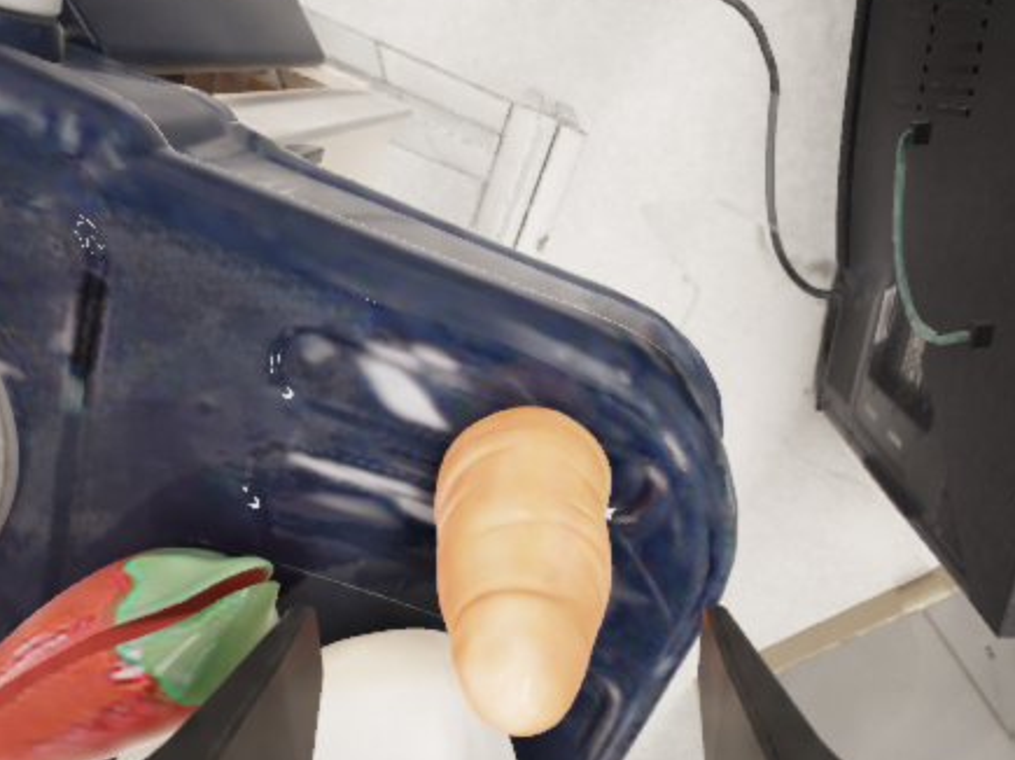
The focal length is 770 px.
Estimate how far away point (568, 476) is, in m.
0.12
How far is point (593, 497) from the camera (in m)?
0.12
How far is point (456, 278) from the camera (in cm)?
12.6
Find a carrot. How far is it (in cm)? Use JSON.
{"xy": [523, 597], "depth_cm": 9.6}
